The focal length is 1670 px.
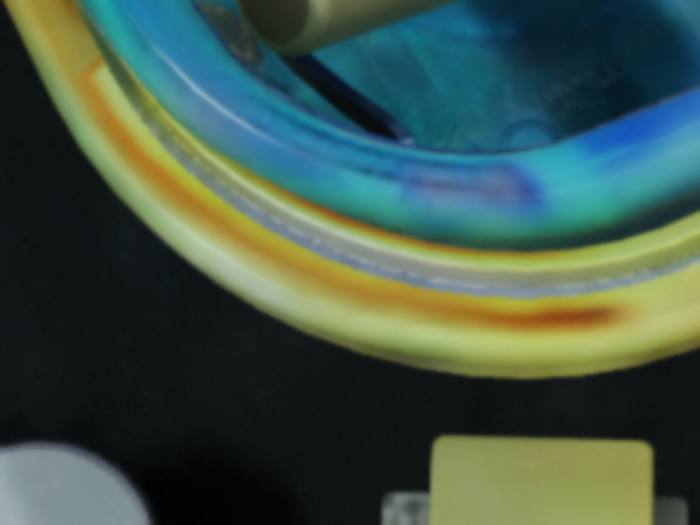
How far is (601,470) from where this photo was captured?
185mm

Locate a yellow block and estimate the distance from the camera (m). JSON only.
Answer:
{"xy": [584, 516], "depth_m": 0.184}

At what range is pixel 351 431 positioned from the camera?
0.28m

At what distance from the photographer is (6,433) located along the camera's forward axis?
29.1 cm

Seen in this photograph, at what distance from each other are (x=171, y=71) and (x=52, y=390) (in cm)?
14.0

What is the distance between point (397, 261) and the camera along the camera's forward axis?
159 mm

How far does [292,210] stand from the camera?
0.524ft

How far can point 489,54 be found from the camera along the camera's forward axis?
11.71 inches

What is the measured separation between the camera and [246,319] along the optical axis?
0.958ft

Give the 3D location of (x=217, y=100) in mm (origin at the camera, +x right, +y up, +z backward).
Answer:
(-13, 15, -161)

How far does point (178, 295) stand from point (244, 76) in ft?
0.44

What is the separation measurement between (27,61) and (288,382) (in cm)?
7.7

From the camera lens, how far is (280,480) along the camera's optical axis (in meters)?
0.28

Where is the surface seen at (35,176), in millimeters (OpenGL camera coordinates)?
(-55, 15, -303)
